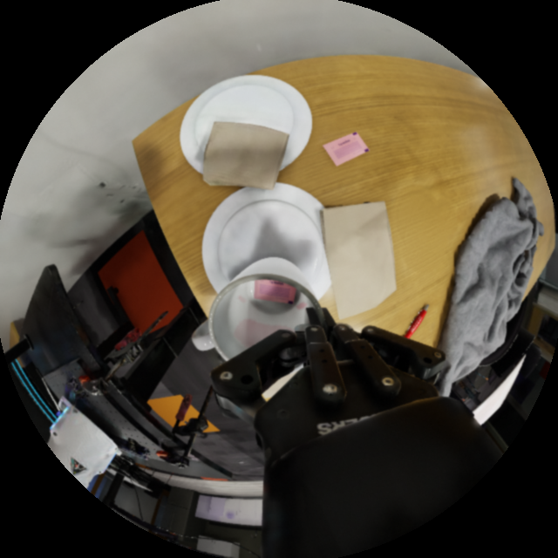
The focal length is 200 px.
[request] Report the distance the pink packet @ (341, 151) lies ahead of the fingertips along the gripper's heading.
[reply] About 10.1 cm.
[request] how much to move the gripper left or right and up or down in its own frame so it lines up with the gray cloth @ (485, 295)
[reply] Move 36.9 cm right and 1.4 cm down.
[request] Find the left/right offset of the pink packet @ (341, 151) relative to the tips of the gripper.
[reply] Just about 5.4 cm right.
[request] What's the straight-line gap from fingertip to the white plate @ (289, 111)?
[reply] Around 25.9 cm, I'd say.
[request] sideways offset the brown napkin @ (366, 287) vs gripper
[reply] About 9.9 cm right.
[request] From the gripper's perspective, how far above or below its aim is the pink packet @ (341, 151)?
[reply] Target offset 18.7 cm up.
